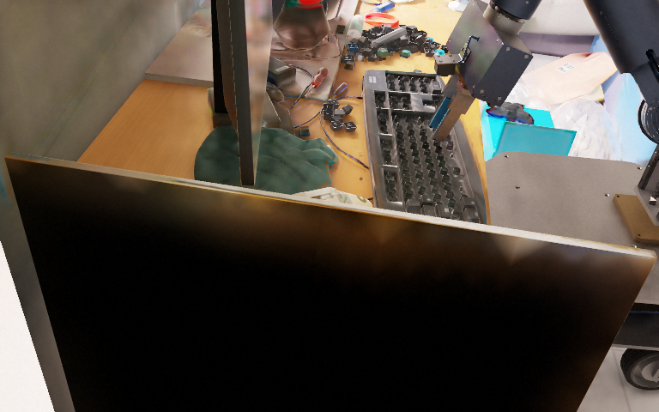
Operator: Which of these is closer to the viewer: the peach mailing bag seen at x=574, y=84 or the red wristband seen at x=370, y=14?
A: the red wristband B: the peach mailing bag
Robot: A: the red wristband
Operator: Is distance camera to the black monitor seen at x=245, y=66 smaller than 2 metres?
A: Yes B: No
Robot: A: Yes
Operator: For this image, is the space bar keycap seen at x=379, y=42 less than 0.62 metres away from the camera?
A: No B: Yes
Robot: A: No
